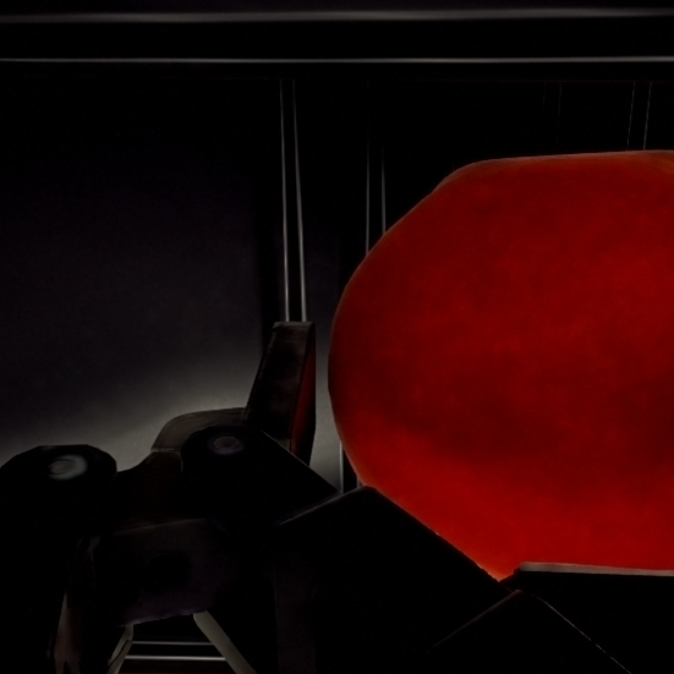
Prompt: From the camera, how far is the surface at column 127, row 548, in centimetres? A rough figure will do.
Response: I'd estimate 11 centimetres.

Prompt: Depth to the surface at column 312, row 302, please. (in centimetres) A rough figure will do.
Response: Maybe 21 centimetres.

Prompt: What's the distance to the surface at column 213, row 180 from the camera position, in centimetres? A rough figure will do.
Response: The surface at column 213, row 180 sits about 20 centimetres away.

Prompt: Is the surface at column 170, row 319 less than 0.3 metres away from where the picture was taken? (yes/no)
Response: Yes

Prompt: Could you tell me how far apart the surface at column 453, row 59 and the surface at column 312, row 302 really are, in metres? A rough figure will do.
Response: It's about 0.07 metres.

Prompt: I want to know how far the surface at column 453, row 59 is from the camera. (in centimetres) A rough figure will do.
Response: Its depth is about 15 centimetres.

